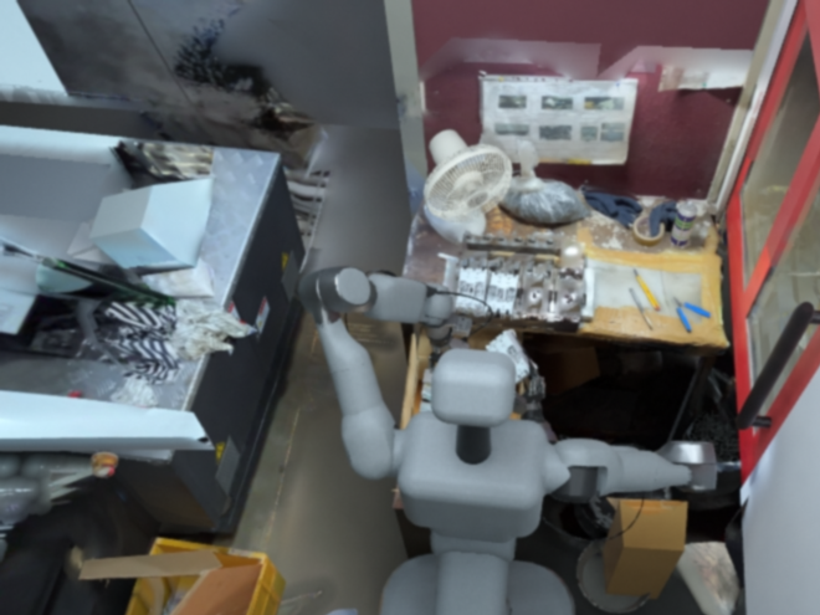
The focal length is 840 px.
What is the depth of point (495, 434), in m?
1.72
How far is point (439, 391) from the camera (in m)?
1.48
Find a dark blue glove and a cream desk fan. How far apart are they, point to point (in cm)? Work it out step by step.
Dark blue glove: pixel (625, 213), depth ≈ 260.2 cm
Cream desk fan: pixel (460, 182), depth ≈ 236.0 cm
Gap across the image ≈ 50.8 cm
Depth gap = 260.2 - 236.0 = 24.2 cm
Total distance = sqrt(gap across the image^2 + depth gap^2) = sqrt(50.8^2 + 24.2^2) = 56.3 cm
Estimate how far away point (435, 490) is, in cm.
166.8
